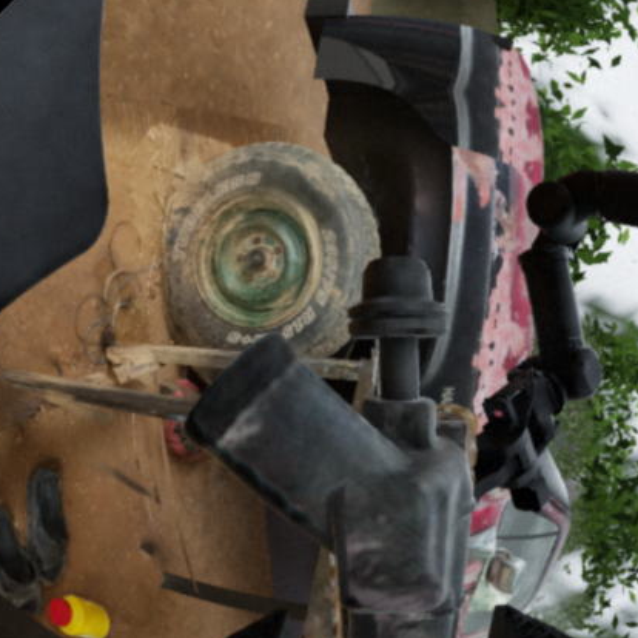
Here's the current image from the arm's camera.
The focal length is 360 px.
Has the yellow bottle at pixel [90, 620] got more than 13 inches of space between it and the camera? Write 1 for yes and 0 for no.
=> 1
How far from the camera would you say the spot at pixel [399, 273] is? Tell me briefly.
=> Looks like 3.5 inches.
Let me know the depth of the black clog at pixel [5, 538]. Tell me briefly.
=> 16.8 inches, roughly.
